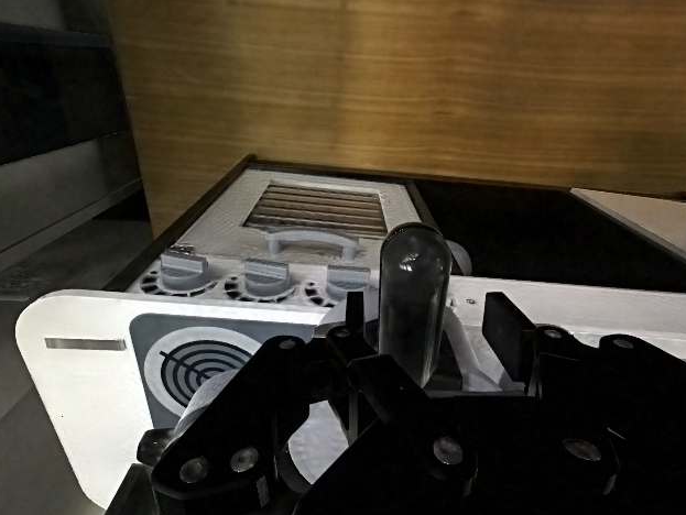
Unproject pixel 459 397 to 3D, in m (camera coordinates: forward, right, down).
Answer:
(0.094, 0.030, 0.036)

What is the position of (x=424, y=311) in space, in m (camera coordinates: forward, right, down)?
(0.148, 0.033, 0.022)

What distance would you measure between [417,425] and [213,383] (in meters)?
0.246

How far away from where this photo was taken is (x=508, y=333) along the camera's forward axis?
13.8 cm

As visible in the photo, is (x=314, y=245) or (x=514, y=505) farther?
(x=314, y=245)

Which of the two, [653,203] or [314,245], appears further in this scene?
[653,203]

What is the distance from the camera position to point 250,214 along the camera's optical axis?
0.492 m

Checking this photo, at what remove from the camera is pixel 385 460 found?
7.3 centimetres

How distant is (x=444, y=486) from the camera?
63 mm

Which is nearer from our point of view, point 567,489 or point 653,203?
point 567,489

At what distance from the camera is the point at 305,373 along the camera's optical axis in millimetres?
114

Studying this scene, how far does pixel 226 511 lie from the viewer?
0.068m

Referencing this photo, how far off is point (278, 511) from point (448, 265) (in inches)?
4.08

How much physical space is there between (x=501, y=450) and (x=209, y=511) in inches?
2.33

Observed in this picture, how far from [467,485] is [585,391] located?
0.137 feet

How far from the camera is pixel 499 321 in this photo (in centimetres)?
14.7

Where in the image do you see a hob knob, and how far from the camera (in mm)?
(172, 265), 316 mm

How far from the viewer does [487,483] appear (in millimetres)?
67
